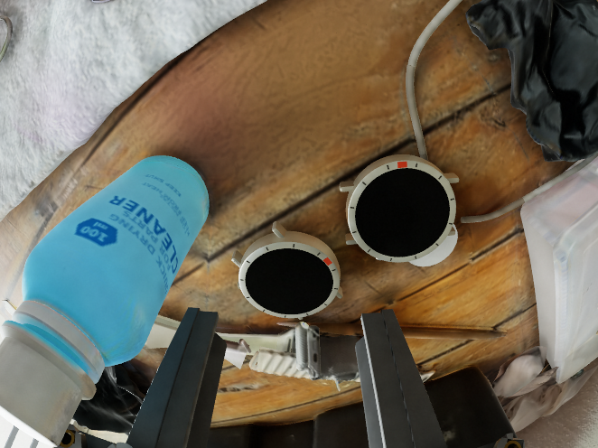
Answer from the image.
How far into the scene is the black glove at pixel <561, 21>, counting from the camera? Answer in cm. 5.8 cm
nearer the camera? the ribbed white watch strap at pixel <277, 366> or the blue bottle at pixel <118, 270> The blue bottle
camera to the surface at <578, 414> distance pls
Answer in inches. 7.1 in
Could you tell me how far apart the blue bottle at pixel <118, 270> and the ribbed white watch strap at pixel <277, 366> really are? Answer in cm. 13.8 cm
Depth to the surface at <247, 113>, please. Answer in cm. 10.5 cm
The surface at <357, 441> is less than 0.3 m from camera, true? Yes
